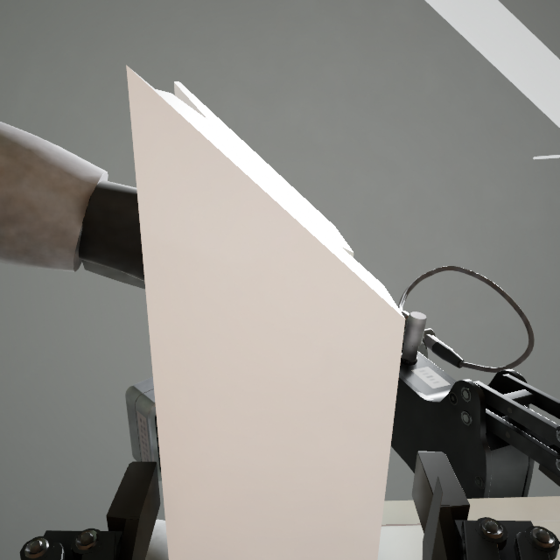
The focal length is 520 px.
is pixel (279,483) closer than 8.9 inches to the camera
yes
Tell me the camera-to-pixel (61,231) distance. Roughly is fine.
~13 inches
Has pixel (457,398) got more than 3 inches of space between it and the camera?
yes
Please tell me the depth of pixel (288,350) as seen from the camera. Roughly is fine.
~5 inches
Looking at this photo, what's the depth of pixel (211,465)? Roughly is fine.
~5 inches
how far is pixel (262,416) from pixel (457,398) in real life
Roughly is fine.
~5 inches
